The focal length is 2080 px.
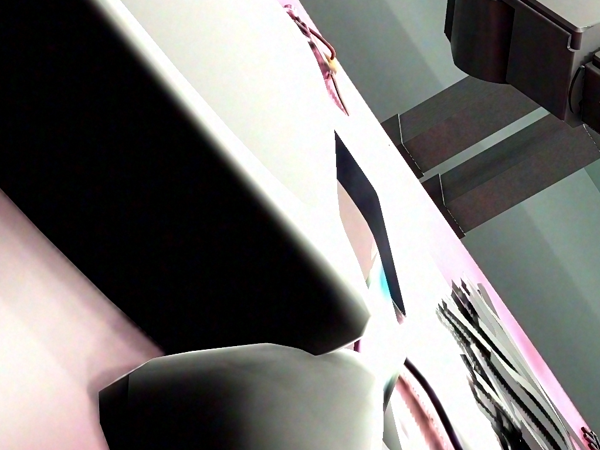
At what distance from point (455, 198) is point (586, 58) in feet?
2.045

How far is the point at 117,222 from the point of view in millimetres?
884

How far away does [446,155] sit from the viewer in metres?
2.384

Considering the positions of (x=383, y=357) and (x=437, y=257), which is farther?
(x=437, y=257)

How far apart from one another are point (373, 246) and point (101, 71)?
1.127ft

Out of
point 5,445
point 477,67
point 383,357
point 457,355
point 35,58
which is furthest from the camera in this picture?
point 477,67

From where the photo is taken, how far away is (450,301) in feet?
4.890

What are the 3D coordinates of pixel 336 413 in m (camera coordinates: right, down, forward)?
(0.017, 0.087, 0.959)

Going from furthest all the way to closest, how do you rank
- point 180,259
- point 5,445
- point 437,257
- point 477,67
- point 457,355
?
point 477,67 > point 437,257 > point 457,355 > point 180,259 > point 5,445

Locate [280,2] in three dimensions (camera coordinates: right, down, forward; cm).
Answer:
(-1.5, -16.4, 153.7)

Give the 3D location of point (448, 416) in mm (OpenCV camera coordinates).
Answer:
(87, 112, 1215)

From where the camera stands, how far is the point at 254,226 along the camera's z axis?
895 millimetres

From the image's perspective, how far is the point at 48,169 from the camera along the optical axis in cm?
86.3

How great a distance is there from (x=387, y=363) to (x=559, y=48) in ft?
2.528

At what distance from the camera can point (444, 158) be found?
2.386 metres

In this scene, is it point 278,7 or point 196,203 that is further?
point 278,7

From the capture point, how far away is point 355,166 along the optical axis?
1409mm

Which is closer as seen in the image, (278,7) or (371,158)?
(278,7)

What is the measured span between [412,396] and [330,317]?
0.302 metres

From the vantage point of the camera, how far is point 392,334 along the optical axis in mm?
1098

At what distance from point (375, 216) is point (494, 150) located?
108.5 centimetres

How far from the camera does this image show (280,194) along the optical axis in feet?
3.069

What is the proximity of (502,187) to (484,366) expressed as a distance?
0.969 m
